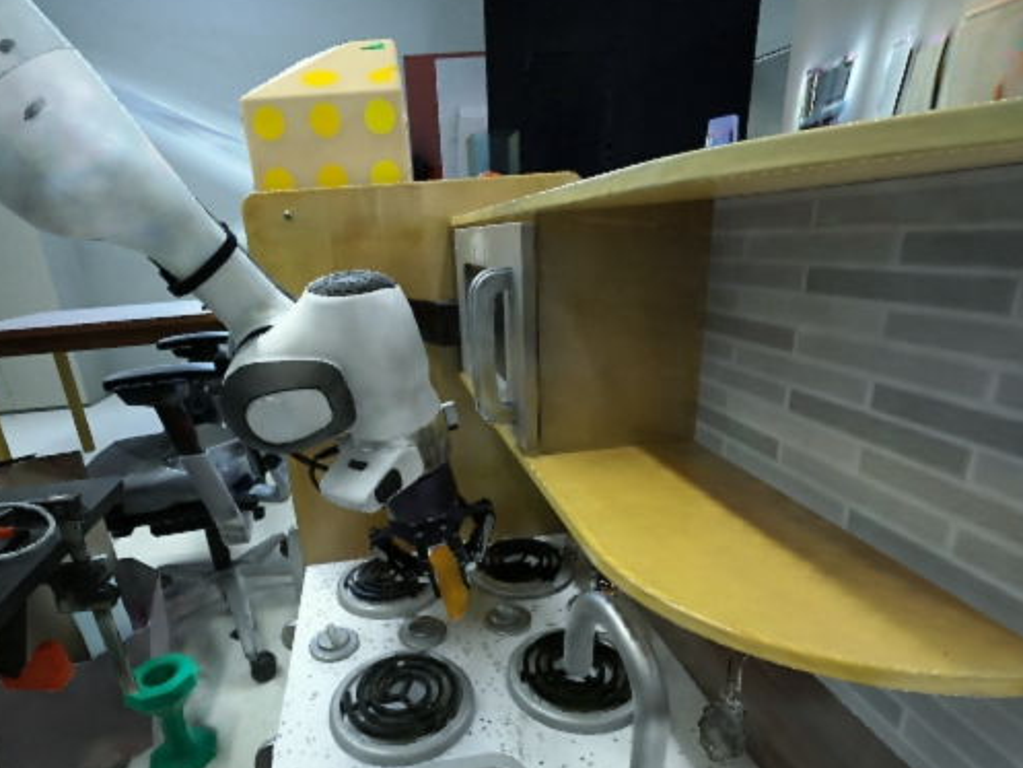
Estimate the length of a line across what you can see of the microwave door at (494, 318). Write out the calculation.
True span: about 15.8 cm
Endpoints: (493, 224), (496, 423)
Span in the image = sqrt((496 - 493)^2 + (423 - 224)^2) = 199 px
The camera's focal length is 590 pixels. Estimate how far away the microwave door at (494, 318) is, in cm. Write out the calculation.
Distance = focal length * true span / span in the image = 590 * 15.8 / 199 = 46.8 cm
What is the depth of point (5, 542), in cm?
58.2
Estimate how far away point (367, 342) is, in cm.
45.8
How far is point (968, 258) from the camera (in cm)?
22.9
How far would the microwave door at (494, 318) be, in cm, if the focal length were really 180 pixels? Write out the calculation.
Distance = focal length * true span / span in the image = 180 * 15.8 / 199 = 14.3 cm
